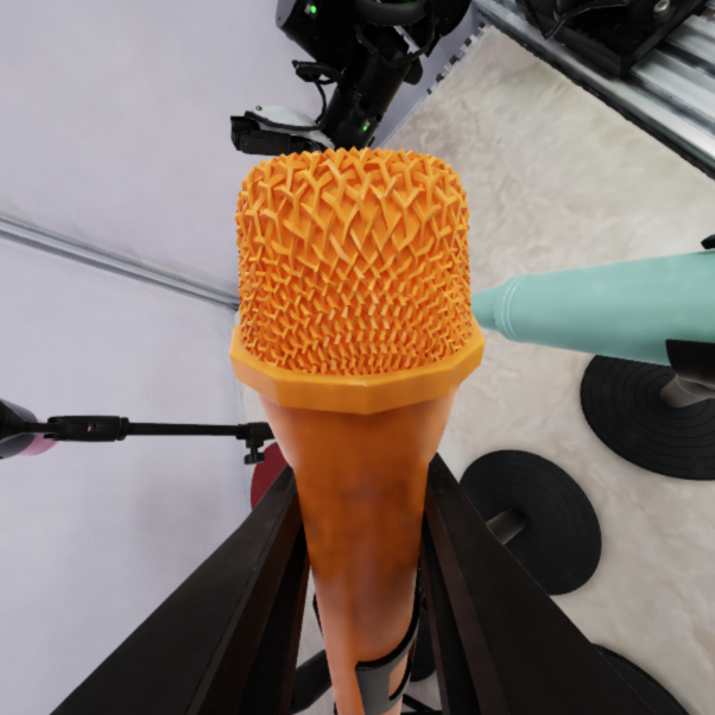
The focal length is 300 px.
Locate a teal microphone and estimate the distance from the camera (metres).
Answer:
(624, 298), 0.082 metres

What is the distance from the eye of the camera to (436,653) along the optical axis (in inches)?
3.00

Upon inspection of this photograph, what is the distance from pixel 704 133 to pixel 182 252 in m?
0.793

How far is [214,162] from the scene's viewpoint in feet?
1.755

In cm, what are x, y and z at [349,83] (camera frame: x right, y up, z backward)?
(-0.8, 27.9, -30.5)

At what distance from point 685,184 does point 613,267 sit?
27.6 cm

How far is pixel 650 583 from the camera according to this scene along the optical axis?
0.219 m

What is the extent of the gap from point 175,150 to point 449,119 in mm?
441

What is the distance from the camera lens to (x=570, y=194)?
301mm

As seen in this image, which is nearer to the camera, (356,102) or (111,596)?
(356,102)

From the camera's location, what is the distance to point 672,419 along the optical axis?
0.216m

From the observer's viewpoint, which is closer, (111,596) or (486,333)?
(486,333)

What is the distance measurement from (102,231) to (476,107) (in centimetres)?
67.6

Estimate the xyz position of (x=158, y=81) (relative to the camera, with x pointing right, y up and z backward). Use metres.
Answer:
(-0.282, 0.392, -0.431)

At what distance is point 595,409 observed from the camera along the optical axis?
251mm

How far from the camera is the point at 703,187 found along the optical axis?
237 millimetres

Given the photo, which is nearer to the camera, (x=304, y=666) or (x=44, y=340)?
(x=304, y=666)

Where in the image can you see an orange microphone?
(343,384)

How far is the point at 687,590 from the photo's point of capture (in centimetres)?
20.7
